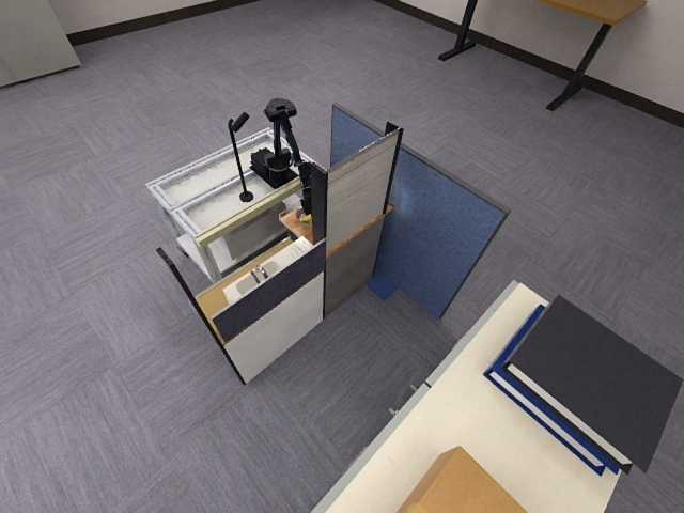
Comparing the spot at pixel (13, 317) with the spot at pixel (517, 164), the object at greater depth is the spot at pixel (517, 164).
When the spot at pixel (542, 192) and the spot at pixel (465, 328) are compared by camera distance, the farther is the spot at pixel (542, 192).
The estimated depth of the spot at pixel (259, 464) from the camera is 1.3 m.
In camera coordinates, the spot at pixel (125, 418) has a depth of 1.4 m.
